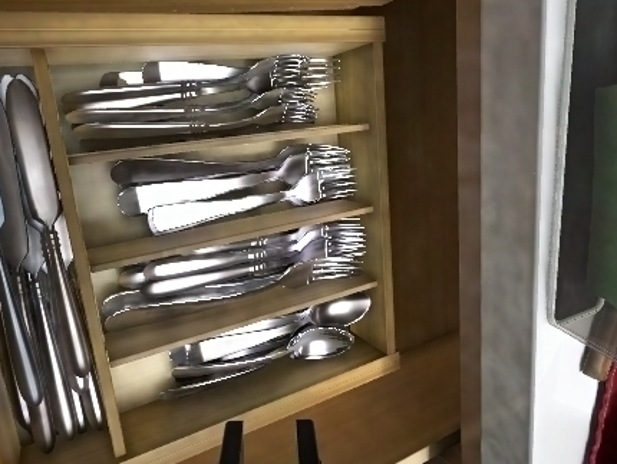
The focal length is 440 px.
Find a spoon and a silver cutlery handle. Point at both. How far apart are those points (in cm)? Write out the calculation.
Spoon: pixel (207, 369), depth ≈ 34.9 cm
Silver cutlery handle: pixel (20, 117), depth ≈ 26.5 cm
Difference across the image ≈ 20.7 cm
Depth difference = 34.9 - 26.5 = 8.4 cm
Distance = sqrt(difference across the image^2 + depth difference^2) = sqrt(20.7^2 + 8.4^2) = 22.3 cm
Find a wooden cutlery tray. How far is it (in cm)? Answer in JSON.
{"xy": [66, 61], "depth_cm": 27.9}
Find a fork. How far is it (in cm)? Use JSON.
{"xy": [147, 196], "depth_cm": 32.0}
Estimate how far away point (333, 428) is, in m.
0.386
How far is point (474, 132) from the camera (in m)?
0.279
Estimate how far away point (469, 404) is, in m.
0.327
